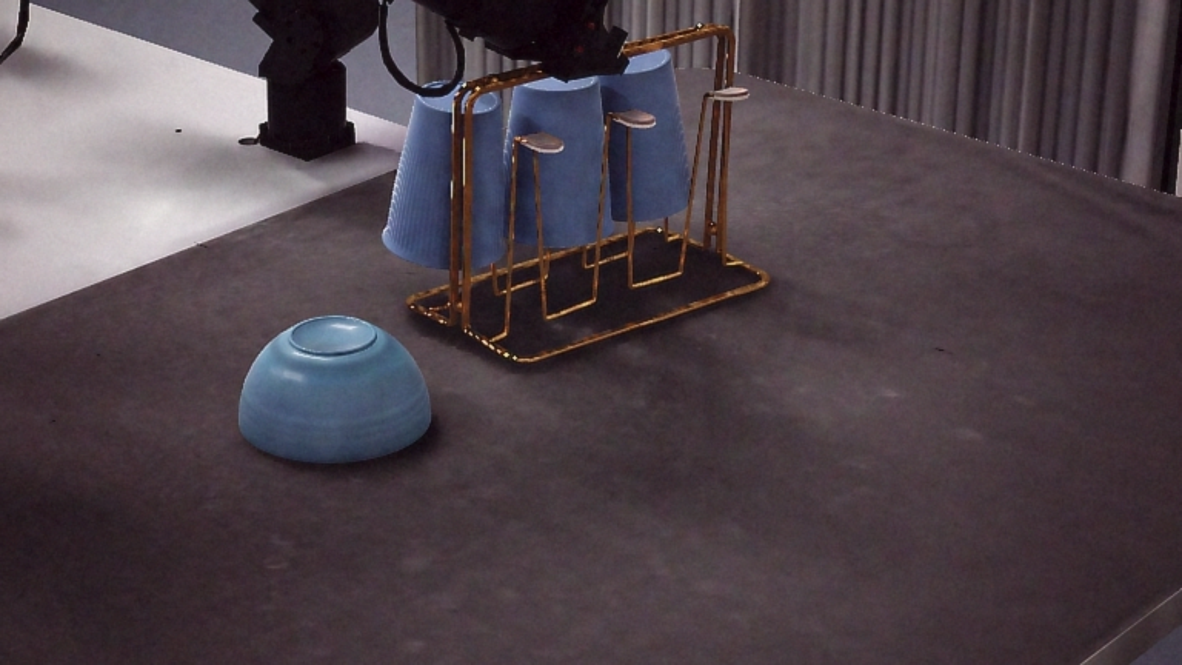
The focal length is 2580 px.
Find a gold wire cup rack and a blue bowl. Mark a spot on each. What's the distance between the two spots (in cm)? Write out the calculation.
Gold wire cup rack: pixel (548, 143), depth: about 163.7 cm
Blue bowl: pixel (339, 393), depth: about 155.3 cm
Gap in the image plane: about 20.0 cm
Depth gap = 163.7 - 155.3 = 8.4 cm
Total distance = sqrt(gap in the image plane^2 + depth gap^2) = sqrt(20.0^2 + 8.4^2) = 21.7 cm
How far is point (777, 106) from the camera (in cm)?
214.8
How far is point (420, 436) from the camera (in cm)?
159.0
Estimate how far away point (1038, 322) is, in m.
1.760
